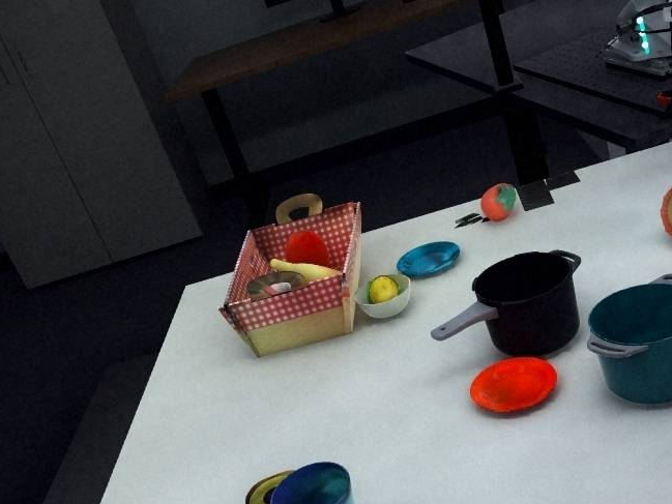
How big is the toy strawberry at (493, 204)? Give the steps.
True size: about 5.7 cm
Edges: (482, 211), (515, 194)
Size in the image = sqrt((515 - 482)^2 + (211 - 194)^2) = 37 px
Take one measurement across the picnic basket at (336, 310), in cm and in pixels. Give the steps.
True size: about 18.3 cm
Edges: (235, 269), (358, 285)
Size in the image = sqrt((358 - 235)^2 + (285 - 269)^2) = 124 px
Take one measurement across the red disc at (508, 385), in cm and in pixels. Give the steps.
True size: about 9.7 cm
Edges: (470, 395), (556, 373)
Size in the image = sqrt((556 - 470)^2 + (395 - 373)^2) = 89 px
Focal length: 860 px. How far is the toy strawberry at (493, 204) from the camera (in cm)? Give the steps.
Distance from the camera = focal length * true size / size in the image = 860 * 5.7 / 37 = 132.5 cm
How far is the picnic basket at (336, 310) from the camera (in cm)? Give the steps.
Distance from the camera = focal length * true size / size in the image = 860 * 18.3 / 124 = 126.9 cm
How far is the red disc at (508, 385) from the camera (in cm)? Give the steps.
Distance from the camera = focal length * true size / size in the image = 860 * 9.7 / 89 = 93.7 cm
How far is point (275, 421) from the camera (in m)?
1.05
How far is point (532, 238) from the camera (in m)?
1.27
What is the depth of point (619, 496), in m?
0.77
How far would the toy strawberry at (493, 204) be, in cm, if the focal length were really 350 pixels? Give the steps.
Distance from the camera = focal length * true size / size in the image = 350 * 5.7 / 37 = 53.9 cm
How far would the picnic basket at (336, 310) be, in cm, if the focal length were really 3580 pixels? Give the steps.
Distance from the camera = focal length * true size / size in the image = 3580 * 18.3 / 124 = 528.3 cm
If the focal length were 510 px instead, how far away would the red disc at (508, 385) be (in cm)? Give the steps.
Distance from the camera = focal length * true size / size in the image = 510 * 9.7 / 89 = 55.6 cm
